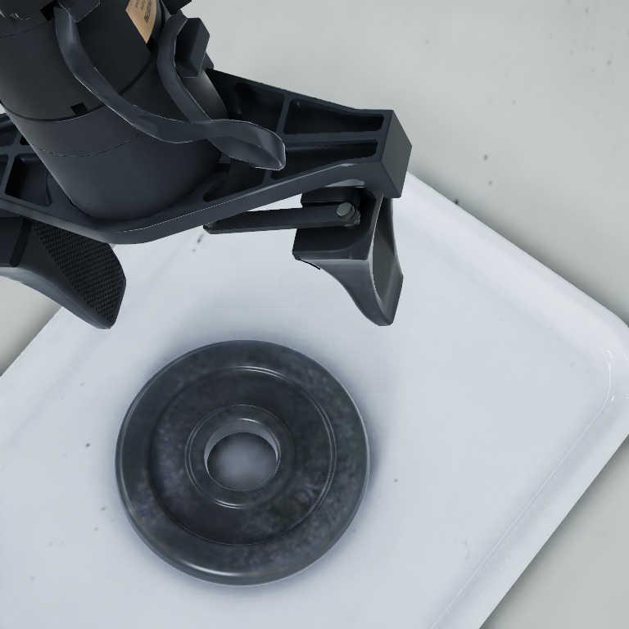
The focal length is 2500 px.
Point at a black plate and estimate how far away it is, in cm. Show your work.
Pixel: (318, 484)
Edges: (114, 462), (369, 462)
Apparent size = 369 - 114 = 255 px
Actual size ~ 9.3 cm
Distance from the camera = focal length * actual size / apparent size = 2500 * 9.3 / 255 = 91.2 cm
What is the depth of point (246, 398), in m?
0.921
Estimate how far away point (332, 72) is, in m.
0.991
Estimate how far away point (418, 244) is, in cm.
95.7
